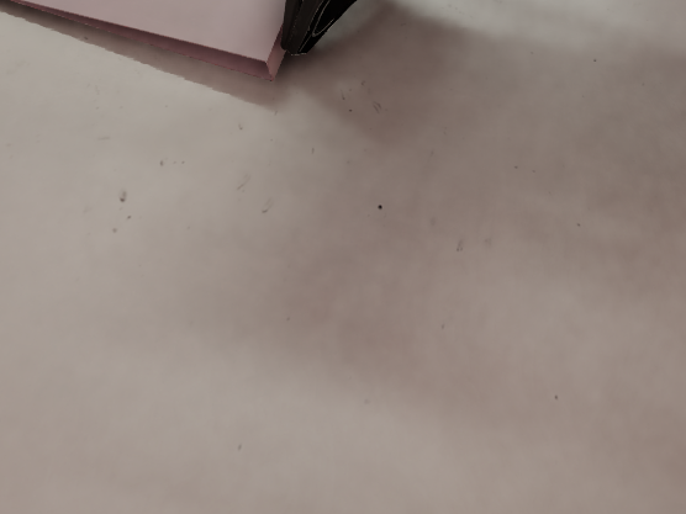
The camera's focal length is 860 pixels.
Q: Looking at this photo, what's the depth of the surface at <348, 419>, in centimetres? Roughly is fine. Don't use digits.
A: thirty-eight centimetres
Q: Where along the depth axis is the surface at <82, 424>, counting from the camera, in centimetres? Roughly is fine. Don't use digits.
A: thirty-eight centimetres
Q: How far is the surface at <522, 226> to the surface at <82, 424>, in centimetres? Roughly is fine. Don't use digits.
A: twenty-two centimetres
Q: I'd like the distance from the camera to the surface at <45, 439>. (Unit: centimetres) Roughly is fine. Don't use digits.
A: thirty-eight centimetres
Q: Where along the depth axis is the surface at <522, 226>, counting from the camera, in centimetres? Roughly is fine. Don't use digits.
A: forty-one centimetres
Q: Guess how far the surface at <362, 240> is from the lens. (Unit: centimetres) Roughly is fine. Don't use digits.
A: forty-one centimetres
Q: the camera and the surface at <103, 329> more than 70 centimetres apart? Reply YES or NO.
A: NO
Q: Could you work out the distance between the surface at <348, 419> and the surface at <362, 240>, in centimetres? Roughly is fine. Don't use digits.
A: eight centimetres
